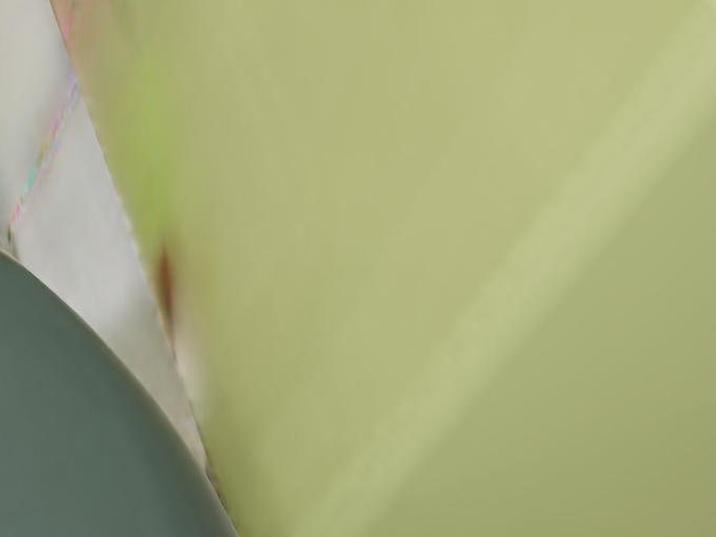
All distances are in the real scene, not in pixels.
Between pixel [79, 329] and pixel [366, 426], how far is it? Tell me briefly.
7.2cm or so.
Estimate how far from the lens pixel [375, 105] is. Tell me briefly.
41.0cm from the camera.
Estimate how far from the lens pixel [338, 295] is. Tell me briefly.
42.5cm.
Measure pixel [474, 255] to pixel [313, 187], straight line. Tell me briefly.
Approximately 7.0cm.
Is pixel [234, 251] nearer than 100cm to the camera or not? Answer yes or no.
Yes
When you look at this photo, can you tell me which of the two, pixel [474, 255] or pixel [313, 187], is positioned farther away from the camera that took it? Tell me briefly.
My answer is pixel [313, 187].
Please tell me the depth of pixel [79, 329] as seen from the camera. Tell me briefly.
It's about 39.5cm away.
